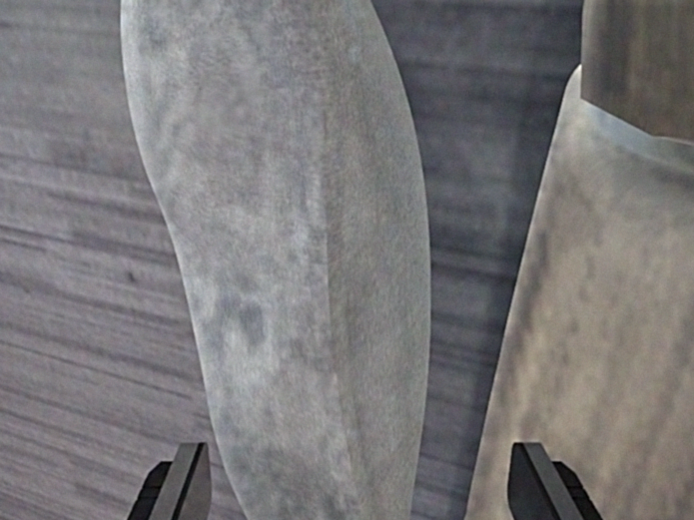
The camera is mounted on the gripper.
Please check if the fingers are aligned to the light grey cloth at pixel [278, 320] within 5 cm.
yep
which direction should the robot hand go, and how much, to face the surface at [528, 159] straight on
right: 15.6 cm and up: 3.4 cm
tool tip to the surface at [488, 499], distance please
11.4 cm
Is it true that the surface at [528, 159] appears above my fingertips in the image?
yep
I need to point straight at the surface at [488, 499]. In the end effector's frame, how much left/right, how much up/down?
right: 6.0 cm and down: 7.1 cm
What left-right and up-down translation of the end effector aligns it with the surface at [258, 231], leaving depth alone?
left: 3.3 cm and up: 5.6 cm
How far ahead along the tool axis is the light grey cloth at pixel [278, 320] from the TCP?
4.9 cm
